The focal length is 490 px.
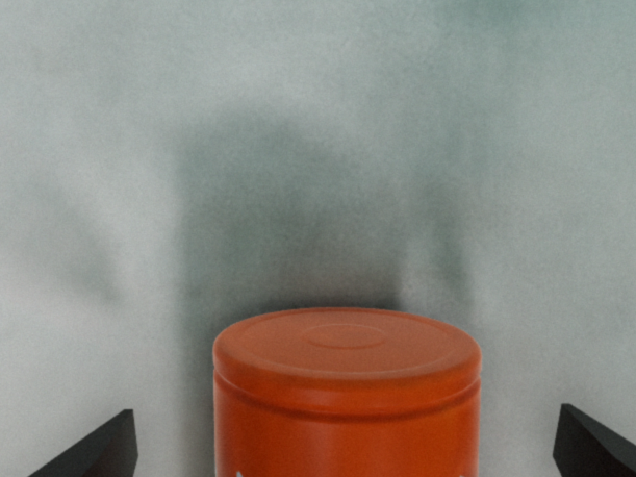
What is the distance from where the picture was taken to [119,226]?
107mm

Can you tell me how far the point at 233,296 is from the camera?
11.0cm

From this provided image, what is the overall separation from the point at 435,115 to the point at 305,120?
28 mm

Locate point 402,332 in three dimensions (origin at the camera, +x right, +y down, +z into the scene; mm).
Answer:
(15, 17, 89)

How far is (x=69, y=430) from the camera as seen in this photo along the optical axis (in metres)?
0.111

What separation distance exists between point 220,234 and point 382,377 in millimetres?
55

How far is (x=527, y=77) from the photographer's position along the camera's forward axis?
0.355 feet

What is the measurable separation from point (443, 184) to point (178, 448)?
0.085 meters

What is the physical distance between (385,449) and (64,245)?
82 millimetres

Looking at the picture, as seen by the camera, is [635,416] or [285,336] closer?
[285,336]

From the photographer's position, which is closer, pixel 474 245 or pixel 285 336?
pixel 285 336

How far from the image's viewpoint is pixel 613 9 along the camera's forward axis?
108mm

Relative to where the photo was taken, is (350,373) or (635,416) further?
(635,416)

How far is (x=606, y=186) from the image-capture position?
11.1 centimetres

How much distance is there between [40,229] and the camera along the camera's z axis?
0.107 m

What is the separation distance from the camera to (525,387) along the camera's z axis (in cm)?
11.4

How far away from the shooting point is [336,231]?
109 millimetres

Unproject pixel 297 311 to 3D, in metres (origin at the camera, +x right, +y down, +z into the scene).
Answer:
(-0.005, 0.016, 0.104)

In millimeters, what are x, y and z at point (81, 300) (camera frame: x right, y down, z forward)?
(-53, 14, 108)

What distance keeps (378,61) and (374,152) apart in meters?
0.019

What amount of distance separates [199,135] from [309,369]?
6.0cm
